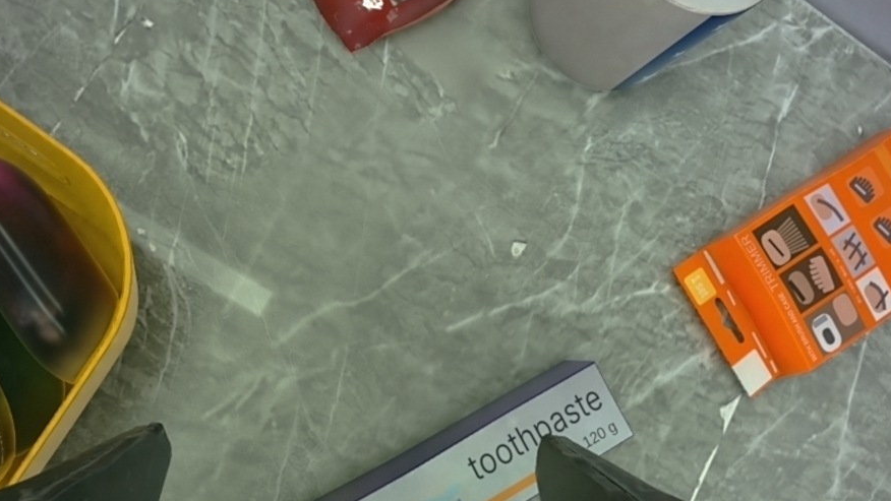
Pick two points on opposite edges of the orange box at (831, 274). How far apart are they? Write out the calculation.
Actual size ≈ 10.4 cm
Edge pixels: (781, 195), (868, 331)
Size in the image = √((868 − 781)² + (331 − 195)²) = 161 px
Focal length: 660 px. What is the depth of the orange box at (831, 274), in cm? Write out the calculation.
Distance = focal length × actual size ÷ size in the image = 660 × 10.4 ÷ 161 = 42.6 cm
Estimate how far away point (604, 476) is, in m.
0.11
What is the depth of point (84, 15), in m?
0.37
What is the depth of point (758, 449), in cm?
43.2
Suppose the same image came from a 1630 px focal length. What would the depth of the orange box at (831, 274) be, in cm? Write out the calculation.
Distance = focal length × actual size ÷ size in the image = 1630 × 10.4 ÷ 161 = 105.3 cm
